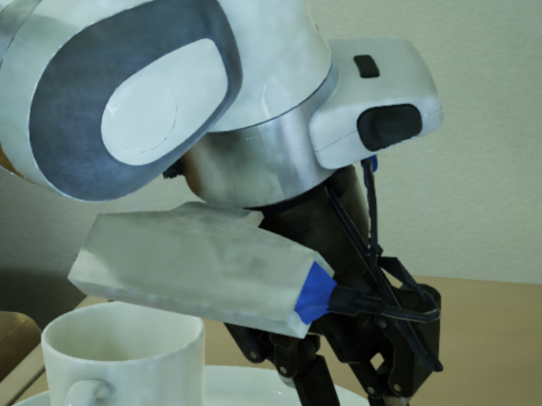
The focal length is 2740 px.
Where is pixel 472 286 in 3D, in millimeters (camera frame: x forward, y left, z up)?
(1878, -138, -57)

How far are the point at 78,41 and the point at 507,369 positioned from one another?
61.4 centimetres

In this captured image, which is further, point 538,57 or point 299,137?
point 538,57

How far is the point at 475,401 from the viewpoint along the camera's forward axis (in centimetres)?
169.6

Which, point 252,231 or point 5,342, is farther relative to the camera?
point 5,342

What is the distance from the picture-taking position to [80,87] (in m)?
1.20

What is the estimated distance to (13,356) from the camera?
6.413ft

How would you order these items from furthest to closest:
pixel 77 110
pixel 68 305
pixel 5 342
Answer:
pixel 68 305, pixel 5 342, pixel 77 110

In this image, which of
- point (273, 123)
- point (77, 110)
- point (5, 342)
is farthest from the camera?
point (5, 342)

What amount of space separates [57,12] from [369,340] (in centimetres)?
27.6

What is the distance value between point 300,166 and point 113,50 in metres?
0.14

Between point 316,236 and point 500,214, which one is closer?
point 316,236

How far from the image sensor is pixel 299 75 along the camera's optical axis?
4.220ft

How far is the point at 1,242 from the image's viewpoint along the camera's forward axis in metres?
2.22

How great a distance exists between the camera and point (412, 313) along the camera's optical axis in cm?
125.7

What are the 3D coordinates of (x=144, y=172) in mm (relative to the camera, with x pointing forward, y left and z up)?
(1227, 57, 14)

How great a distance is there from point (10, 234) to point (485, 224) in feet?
1.30

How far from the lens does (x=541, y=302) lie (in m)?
1.84

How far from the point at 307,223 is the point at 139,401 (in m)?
0.23

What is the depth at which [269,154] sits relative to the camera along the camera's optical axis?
129.4 centimetres

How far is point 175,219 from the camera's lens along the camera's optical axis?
1.32 metres

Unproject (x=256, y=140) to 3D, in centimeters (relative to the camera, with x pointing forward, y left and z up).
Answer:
(129.0, 0.7, 3.0)

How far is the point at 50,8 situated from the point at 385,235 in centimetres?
92.0
